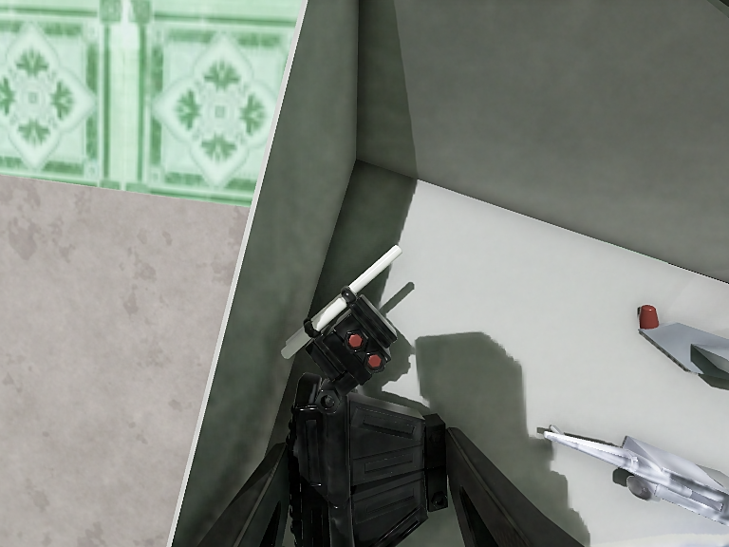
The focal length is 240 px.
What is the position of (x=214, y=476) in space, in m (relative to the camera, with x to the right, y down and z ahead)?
(-0.037, 0.050, 0.058)

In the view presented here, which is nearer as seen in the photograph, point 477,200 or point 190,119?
point 477,200

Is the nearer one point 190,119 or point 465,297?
point 465,297

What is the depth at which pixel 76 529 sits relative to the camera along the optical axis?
134mm

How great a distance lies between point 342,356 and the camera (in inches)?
2.66

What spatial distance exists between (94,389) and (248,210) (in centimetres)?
12.8

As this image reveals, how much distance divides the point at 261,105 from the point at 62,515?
43.2cm

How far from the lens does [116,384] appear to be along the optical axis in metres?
0.123

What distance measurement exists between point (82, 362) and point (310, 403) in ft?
0.456

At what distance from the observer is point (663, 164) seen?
67mm

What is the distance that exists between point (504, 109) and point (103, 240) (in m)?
0.179

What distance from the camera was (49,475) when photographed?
13.2 centimetres

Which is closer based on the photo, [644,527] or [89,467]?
[644,527]

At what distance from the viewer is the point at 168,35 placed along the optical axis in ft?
1.117

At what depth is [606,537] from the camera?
0.358 ft

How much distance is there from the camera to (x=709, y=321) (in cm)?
9.8

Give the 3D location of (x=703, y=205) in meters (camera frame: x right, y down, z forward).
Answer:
(0.107, -0.021, 0.074)
